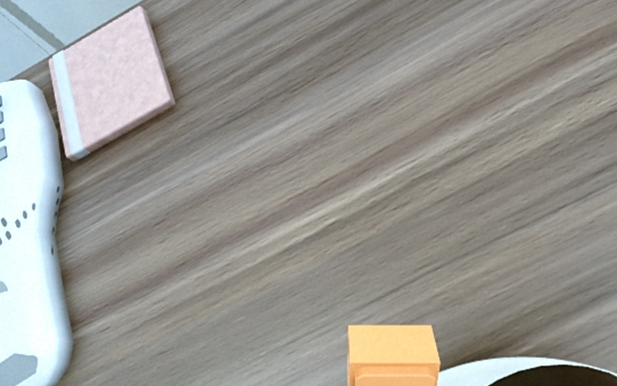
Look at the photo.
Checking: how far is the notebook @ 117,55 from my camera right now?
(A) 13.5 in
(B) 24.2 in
A
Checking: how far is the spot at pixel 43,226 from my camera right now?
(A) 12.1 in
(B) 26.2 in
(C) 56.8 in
A
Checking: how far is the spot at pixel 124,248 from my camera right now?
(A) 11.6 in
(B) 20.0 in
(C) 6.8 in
A
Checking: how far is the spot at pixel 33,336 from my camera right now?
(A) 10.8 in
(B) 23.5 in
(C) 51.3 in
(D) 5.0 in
A
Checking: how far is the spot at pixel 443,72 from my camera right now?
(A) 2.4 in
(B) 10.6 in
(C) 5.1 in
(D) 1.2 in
B
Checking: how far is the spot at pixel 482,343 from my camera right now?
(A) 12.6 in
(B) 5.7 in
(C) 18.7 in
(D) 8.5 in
D
